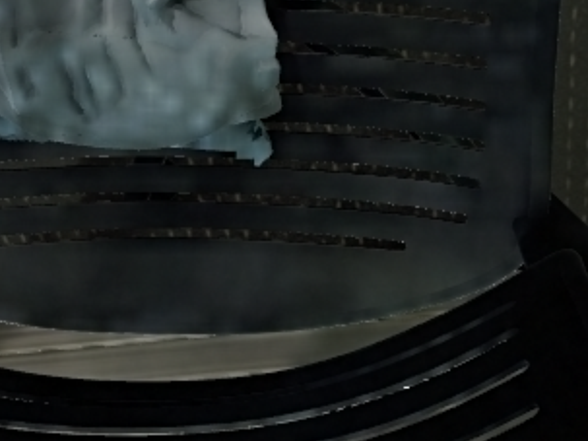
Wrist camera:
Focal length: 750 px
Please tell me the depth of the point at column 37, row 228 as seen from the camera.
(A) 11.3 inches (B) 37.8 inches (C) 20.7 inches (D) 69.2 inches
C
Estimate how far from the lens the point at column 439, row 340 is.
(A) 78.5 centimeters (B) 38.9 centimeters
B
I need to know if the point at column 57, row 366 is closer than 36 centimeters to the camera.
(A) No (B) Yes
A
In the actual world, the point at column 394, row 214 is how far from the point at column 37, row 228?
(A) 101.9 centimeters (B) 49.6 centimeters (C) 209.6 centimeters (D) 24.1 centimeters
D
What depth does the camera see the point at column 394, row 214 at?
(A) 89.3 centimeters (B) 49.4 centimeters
B
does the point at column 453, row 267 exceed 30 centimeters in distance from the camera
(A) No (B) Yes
B
